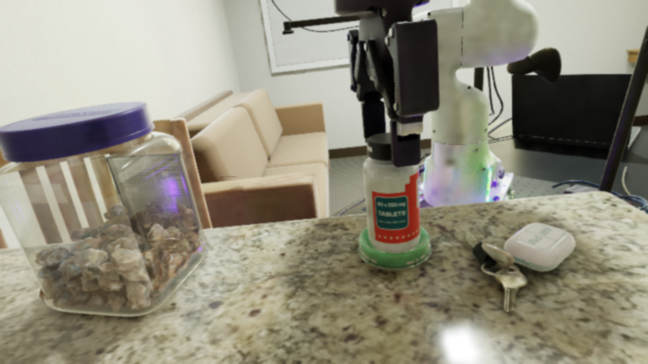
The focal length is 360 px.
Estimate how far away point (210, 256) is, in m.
0.403
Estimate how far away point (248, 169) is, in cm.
179.2
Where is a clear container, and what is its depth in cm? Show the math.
Pixel: (145, 219)
Edges: (88, 152), (124, 316)
Apparent size = sqrt((124 - 88)^2 + (316 - 152)^2) = 168 px
Actual size: about 14.3 cm
Distance from the camera = focal length * actual size / apparent size = 360 * 14.3 / 168 = 30.6 cm
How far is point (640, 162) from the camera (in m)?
1.043
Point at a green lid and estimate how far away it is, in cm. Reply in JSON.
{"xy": [419, 258], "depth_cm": 34.5}
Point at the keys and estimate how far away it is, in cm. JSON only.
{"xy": [512, 285], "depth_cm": 29.7}
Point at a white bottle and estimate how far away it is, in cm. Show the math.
Pixel: (394, 234)
Edges: (366, 205), (420, 203)
Apparent size = sqrt((420 - 366)^2 + (205 - 203)^2) = 54 px
Actual size: about 4.9 cm
Distance from the camera = focal length * actual size / apparent size = 360 * 4.9 / 54 = 32.7 cm
